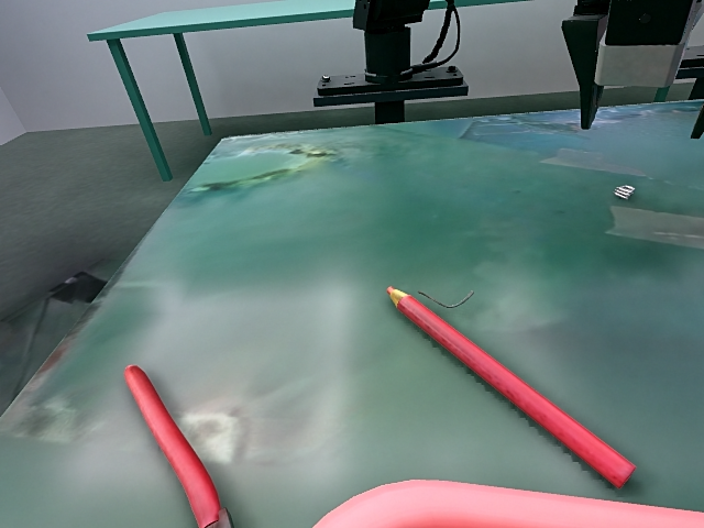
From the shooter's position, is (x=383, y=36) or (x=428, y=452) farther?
(x=383, y=36)

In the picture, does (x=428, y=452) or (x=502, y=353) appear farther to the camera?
(x=502, y=353)

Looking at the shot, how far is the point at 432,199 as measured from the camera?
333 millimetres

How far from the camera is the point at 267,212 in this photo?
0.34 m

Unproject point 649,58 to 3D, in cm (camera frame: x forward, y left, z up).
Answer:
(18.0, -13.4, 9.2)

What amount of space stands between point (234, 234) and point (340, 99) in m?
0.32

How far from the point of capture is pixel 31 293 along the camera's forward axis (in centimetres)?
144.6

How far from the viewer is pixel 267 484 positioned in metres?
0.16

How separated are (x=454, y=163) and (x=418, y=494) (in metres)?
0.34

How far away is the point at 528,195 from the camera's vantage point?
326 mm

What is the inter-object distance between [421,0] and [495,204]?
31.6cm

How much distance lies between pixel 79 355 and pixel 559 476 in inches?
9.69

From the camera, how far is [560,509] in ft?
0.27

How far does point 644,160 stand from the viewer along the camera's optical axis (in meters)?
0.36

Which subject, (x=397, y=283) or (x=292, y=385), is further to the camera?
(x=397, y=283)

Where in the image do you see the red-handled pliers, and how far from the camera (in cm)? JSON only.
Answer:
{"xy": [143, 392], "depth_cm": 19.3}

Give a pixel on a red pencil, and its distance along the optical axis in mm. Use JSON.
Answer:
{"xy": [613, 472], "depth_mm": 148}

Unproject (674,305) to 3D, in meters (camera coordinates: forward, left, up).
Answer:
(0.219, -0.177, -0.023)

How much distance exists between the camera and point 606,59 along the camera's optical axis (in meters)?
0.19
